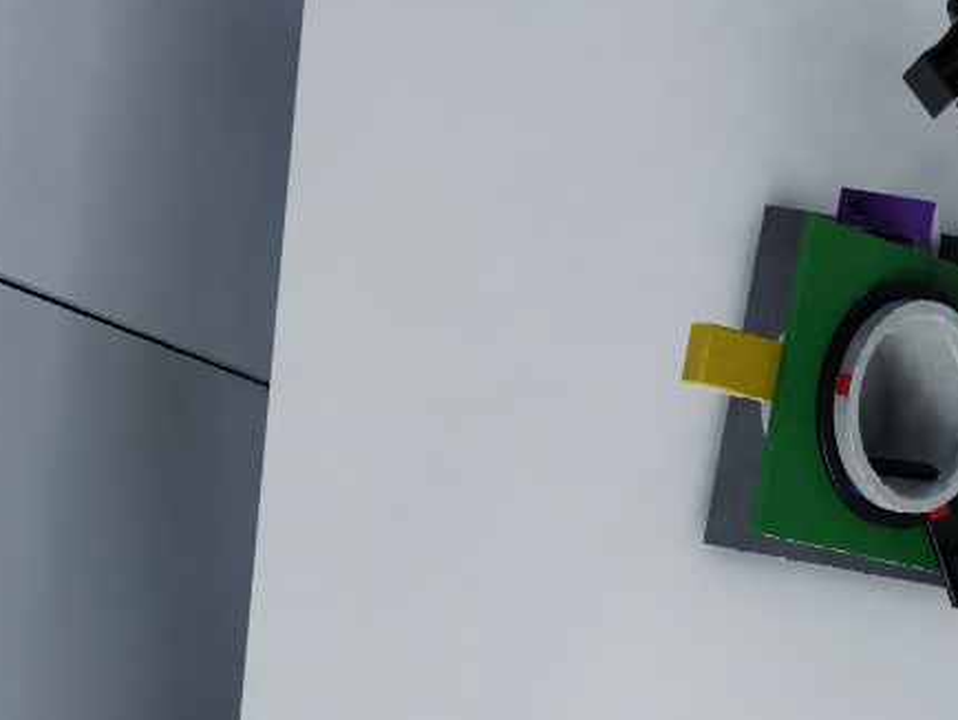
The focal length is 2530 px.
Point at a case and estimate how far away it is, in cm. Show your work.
Position in the image: (908, 414)
Opposite edges: (891, 509), (933, 300)
Size in pixels = sqrt((933 - 891)^2 + (509 - 300)^2) = 213 px
True size ≈ 7.9 cm
Depth = focal length * true size / size in pixels = 2530 * 7.9 / 213 = 93.8 cm
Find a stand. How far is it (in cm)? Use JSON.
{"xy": [817, 277], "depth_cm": 92.8}
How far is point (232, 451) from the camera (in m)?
1.37
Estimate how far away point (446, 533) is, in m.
1.05
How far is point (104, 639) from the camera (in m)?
1.18
